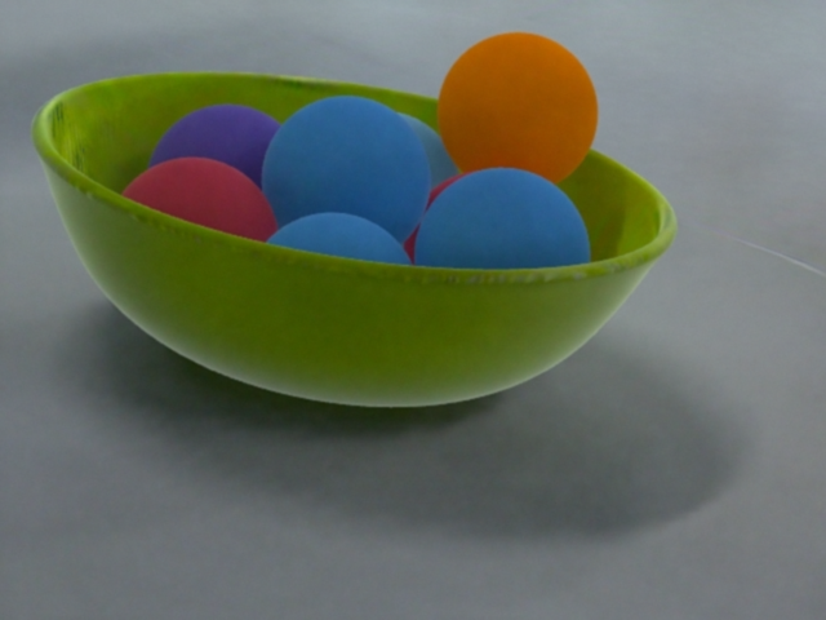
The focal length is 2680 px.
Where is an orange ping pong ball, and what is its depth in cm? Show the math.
Pixel: (497, 92)
Endpoints: (438, 95), (597, 115)
Span in pixels = sqrt((597 - 438)^2 + (115 - 95)^2) = 160 px
Actual span ≈ 3.9 cm
Distance = focal length * actual span / span in pixels = 2680 * 3.9 / 160 = 65.3 cm
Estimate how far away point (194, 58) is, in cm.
86.3
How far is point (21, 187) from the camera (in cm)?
71.5
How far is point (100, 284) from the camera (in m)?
0.603
